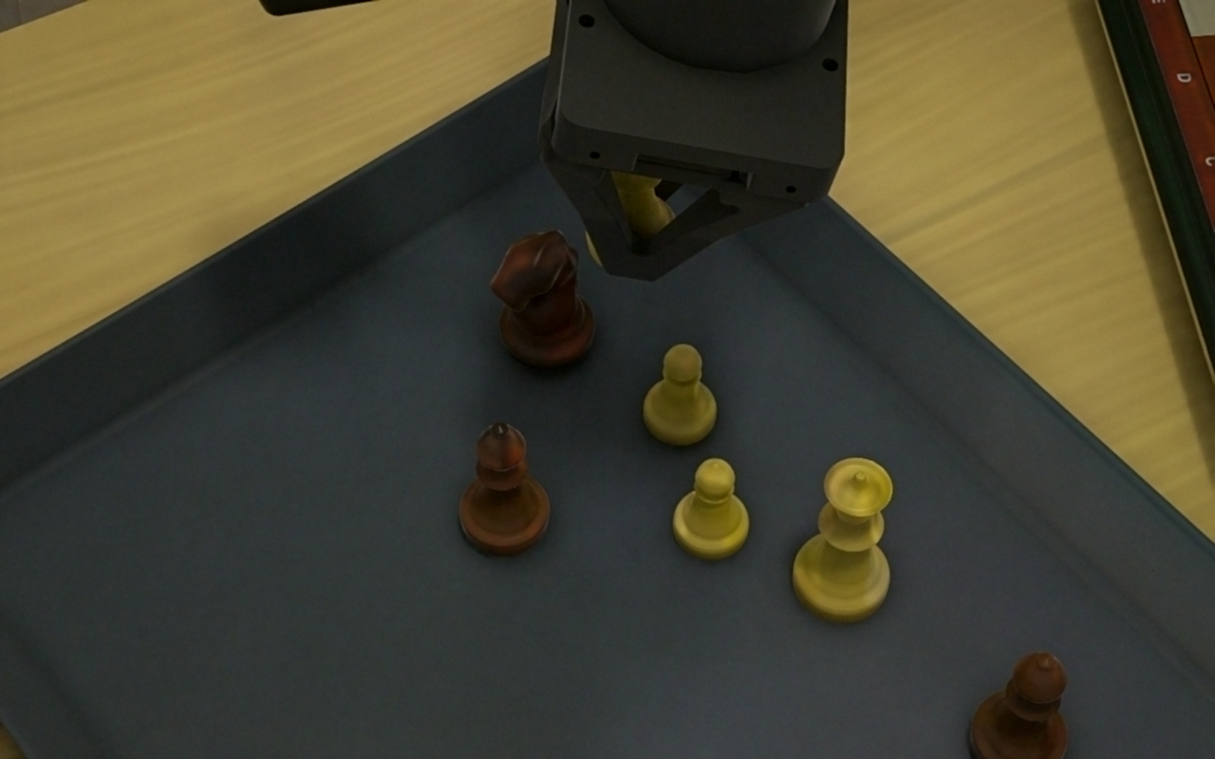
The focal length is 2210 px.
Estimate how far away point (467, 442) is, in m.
0.650
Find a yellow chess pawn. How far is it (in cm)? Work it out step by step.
Position in the image: (693, 403)
Endpoints: (643, 407), (707, 387)
Size in pixels = sqrt((707 - 643)**2 + (407 - 387)**2) = 67 px
True size ~ 2.0 cm
Distance = focal length * true size / size in pixels = 2210 * 2.0 / 67 = 66.0 cm
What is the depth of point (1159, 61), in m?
0.704
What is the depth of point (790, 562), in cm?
62.8
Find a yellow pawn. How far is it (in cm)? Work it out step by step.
Position in the image: (720, 526)
Endpoints: (673, 523), (740, 500)
Size in pixels = sqrt((740 - 673)**2 + (523 - 500)**2) = 71 px
True size ~ 2.0 cm
Distance = focal length * true size / size in pixels = 2210 * 2.0 / 71 = 62.3 cm
